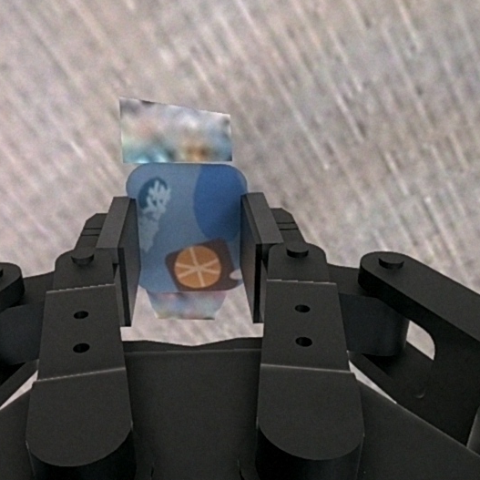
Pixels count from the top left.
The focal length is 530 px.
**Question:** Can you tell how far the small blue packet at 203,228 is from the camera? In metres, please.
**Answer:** 0.152 m.

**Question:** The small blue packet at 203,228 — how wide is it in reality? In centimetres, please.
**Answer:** 2.9 cm.

